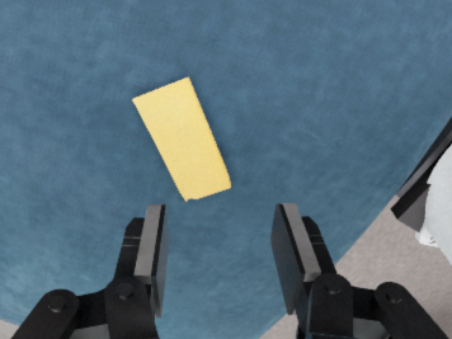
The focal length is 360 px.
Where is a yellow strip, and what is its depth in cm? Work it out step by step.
Position in the image: (187, 127)
Opposite edges: (160, 152), (210, 131)
Span in pixels = √((210 − 160)² + (152 − 131)²) = 54 px
True span ≈ 4.3 cm
Depth = focal length × true span ÷ span in pixels = 360 × 4.3 ÷ 54 = 28.7 cm
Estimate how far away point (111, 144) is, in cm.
27.6
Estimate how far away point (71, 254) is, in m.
0.34
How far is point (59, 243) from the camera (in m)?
0.34
